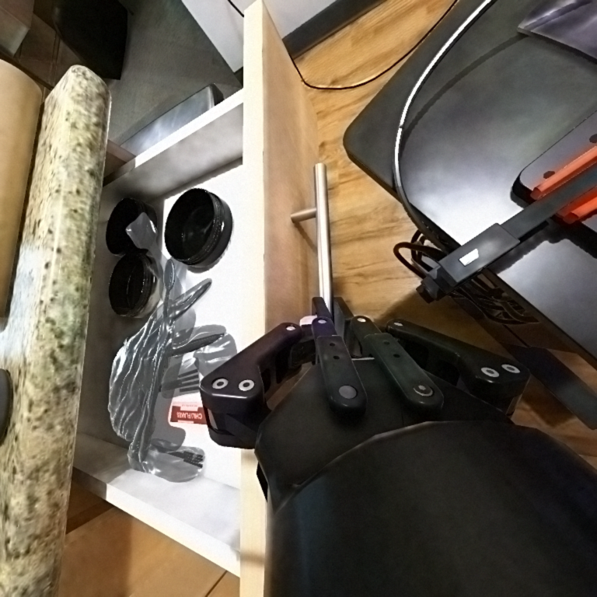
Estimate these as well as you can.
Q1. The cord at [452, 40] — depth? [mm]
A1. 153

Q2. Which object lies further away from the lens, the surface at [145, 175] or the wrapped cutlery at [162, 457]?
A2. surface at [145, 175]

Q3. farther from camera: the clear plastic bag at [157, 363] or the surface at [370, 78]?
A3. surface at [370, 78]

